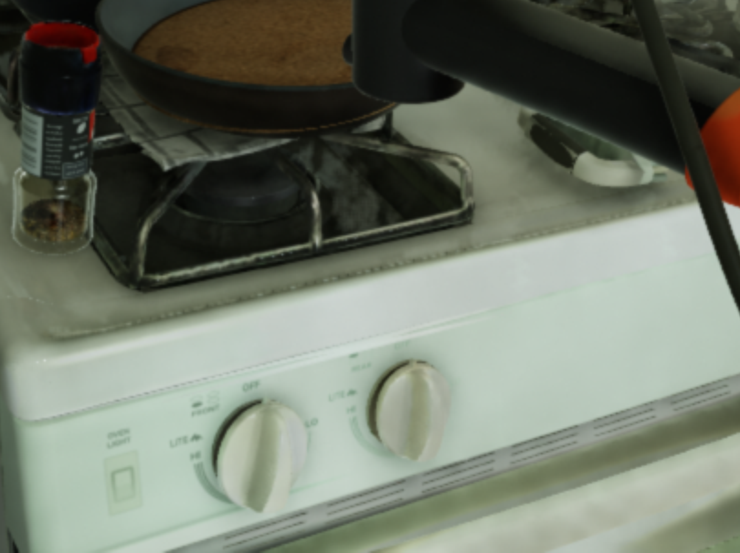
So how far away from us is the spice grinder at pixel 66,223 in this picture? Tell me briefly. It's 74.8 cm away.
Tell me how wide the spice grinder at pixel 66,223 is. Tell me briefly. My estimate is 3.5 cm.
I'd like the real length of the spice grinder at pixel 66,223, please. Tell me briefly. About 12.4 cm, I think.
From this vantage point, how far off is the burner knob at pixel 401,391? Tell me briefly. About 76.7 cm.
